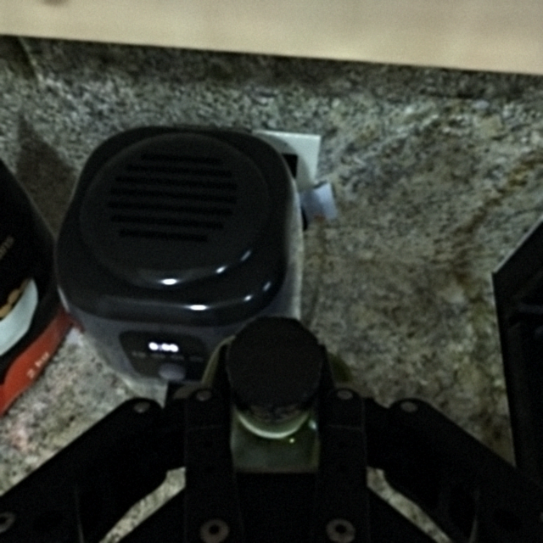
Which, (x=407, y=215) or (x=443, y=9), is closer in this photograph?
(x=443, y=9)

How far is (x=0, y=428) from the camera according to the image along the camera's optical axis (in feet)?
2.041

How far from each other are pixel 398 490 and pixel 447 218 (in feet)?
1.779

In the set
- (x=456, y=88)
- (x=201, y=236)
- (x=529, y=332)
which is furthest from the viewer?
(x=529, y=332)

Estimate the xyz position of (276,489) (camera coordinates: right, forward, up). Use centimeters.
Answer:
(0.1, 11.3, -5.3)

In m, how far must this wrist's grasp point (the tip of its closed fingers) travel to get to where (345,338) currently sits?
0.503

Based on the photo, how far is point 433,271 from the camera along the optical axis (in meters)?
0.737

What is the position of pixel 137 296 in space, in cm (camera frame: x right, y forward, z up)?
(-10.9, 37.5, -2.0)

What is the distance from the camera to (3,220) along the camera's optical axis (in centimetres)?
49.2

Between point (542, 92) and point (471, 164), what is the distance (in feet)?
0.355

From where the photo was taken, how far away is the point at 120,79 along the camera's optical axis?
1.581 ft

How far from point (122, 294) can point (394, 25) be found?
1.077ft

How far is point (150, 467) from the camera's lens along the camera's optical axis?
0.142 m

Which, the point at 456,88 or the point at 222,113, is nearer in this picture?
the point at 456,88

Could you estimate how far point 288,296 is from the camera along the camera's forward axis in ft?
1.381

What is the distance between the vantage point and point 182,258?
37.7 cm

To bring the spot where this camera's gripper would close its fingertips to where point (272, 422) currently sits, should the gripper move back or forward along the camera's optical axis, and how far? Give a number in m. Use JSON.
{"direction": "back", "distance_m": 0.037}

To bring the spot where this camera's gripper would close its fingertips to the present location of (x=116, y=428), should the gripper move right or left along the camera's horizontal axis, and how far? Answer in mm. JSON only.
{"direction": "left", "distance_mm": 45}

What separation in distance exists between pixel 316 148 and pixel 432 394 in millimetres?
376

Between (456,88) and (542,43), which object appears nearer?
(542,43)

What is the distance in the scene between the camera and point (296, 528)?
0.102m

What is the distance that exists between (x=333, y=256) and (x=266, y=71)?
358mm

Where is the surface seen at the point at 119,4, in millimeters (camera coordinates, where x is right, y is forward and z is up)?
(-30, 91, 53)

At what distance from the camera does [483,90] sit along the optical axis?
0.444m

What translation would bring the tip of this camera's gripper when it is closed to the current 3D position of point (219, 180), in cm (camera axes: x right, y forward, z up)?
(-4.8, 21.8, 12.2)

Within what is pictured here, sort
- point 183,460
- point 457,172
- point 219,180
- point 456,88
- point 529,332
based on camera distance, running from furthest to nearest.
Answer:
point 529,332 → point 457,172 → point 456,88 → point 219,180 → point 183,460
